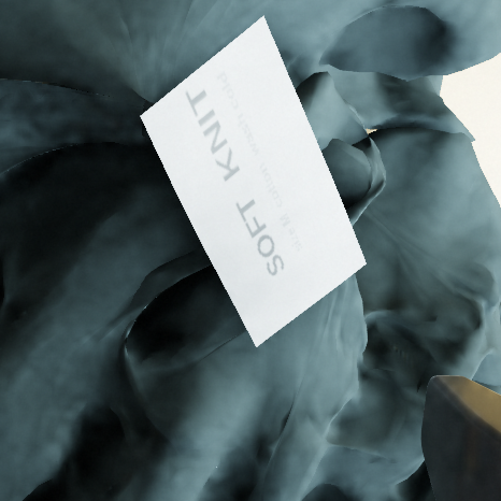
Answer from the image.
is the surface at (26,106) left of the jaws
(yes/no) Yes.
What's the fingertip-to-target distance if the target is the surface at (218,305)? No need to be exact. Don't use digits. Two centimetres.
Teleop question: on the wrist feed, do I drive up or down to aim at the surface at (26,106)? Up.
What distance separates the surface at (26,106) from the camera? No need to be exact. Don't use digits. Eleven centimetres.
